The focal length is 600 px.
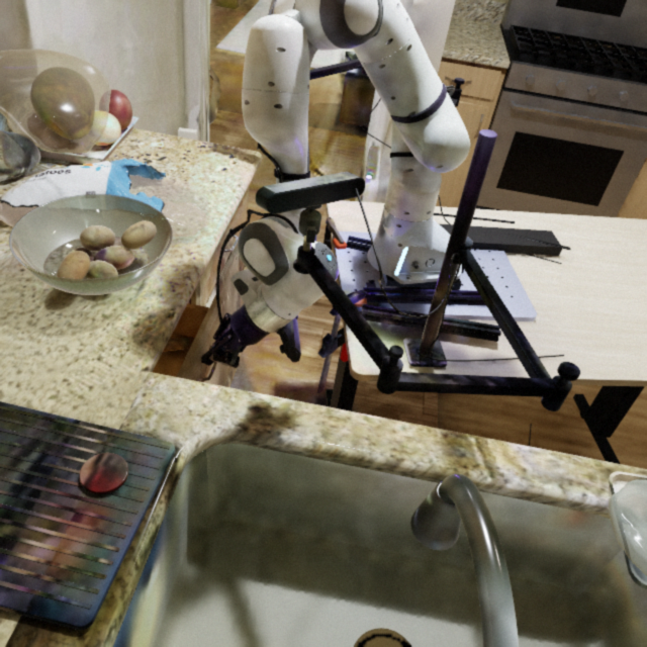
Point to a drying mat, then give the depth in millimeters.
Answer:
(50, 505), 826 millimeters

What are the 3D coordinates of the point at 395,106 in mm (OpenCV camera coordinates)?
(135, -404, 1122)

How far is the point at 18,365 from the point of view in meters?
1.023

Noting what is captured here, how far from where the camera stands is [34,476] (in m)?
0.858

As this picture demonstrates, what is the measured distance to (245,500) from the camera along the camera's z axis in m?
1.078

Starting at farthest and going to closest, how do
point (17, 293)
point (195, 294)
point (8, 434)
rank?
1. point (195, 294)
2. point (17, 293)
3. point (8, 434)

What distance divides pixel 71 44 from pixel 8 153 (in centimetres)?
63.3

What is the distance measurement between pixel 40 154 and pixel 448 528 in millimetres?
1423

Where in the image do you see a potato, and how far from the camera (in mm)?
[98, 233], 1191 mm

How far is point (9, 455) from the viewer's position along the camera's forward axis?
2.878 feet

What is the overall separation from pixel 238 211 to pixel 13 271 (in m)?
0.627

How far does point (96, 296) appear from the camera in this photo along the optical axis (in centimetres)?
117.8

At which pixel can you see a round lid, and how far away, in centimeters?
(98, 477), 85.8 centimeters

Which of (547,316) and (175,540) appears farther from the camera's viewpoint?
(547,316)

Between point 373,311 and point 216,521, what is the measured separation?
529 mm

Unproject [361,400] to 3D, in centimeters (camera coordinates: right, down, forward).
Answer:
(14.4, 29.4, 228.8)

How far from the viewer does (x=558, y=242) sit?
162.6cm

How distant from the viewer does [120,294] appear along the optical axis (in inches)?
46.92

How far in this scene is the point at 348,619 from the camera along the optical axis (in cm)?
100.9

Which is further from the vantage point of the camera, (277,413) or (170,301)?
(170,301)
